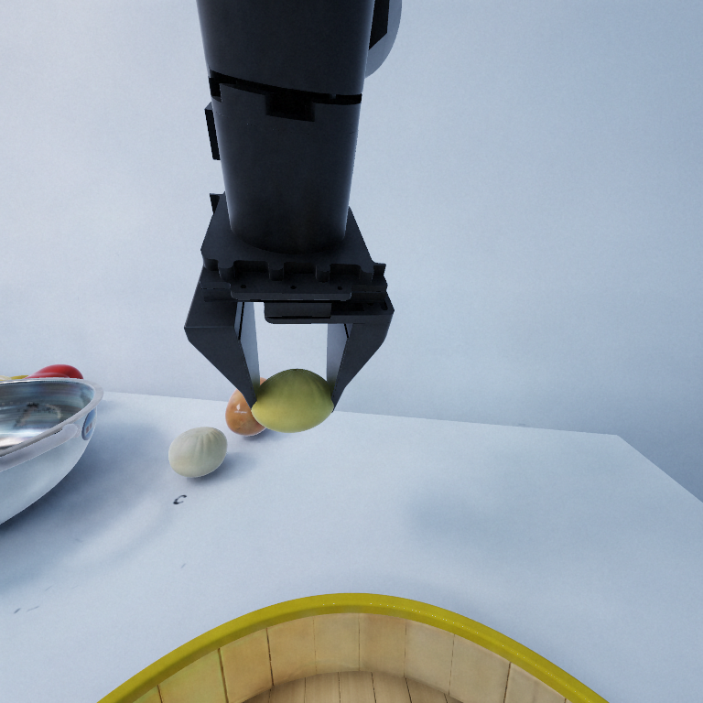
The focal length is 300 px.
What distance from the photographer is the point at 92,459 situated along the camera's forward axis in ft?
1.07

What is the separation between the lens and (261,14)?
0.08 metres

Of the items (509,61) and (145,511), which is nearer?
(145,511)

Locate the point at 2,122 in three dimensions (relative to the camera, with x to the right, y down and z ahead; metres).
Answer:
(-0.538, -0.353, 0.455)

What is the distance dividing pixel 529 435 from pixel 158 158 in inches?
24.18

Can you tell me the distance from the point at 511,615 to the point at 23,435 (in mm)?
525

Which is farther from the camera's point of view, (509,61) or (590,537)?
(509,61)

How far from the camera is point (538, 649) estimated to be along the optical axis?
0.503 feet

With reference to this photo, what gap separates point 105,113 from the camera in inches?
16.35

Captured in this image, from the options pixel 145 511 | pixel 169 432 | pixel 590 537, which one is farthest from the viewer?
pixel 169 432

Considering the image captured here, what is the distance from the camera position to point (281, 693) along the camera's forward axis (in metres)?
0.12

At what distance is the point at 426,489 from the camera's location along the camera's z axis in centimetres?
27.1

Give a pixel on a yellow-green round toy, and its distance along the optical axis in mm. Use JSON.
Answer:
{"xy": [302, 410], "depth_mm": 167}

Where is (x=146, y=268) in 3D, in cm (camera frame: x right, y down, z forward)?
(-31.9, -12.9, 46.0)

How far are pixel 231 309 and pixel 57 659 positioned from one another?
0.664ft

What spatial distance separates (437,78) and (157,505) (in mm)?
508

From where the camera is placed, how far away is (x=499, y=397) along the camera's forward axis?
38.6cm

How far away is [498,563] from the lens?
0.20m
